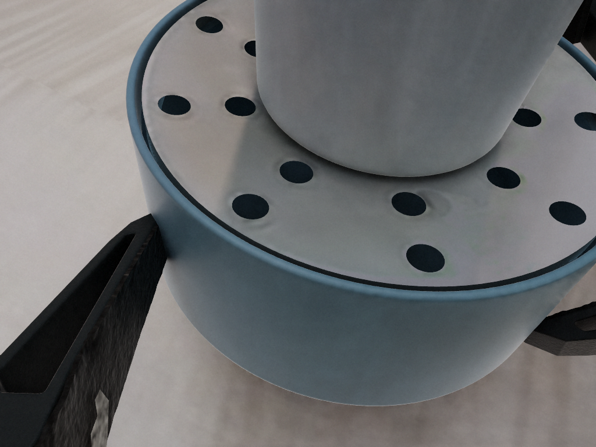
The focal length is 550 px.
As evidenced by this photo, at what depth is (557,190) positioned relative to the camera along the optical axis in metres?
0.114

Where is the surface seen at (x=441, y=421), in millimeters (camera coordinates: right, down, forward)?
(48, 66, 184)

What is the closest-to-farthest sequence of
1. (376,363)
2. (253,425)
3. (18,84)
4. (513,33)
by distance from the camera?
1. (513,33)
2. (376,363)
3. (253,425)
4. (18,84)

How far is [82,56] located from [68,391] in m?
0.256

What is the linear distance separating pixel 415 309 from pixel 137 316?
0.055 m

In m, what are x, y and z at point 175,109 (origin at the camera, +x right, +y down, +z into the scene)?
(-0.035, -0.032, 0.156)

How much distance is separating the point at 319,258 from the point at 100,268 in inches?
1.75

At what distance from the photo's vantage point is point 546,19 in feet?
0.286

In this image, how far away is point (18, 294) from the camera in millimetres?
199

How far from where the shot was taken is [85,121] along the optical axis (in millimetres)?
261

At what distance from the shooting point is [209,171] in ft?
0.353

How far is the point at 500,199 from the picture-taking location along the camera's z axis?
0.366 ft

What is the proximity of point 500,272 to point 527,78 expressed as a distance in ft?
0.118

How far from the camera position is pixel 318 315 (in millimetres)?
99

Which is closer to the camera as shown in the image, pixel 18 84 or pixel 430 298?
pixel 430 298

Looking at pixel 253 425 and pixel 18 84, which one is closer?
pixel 253 425

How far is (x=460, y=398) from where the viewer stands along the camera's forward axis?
190mm
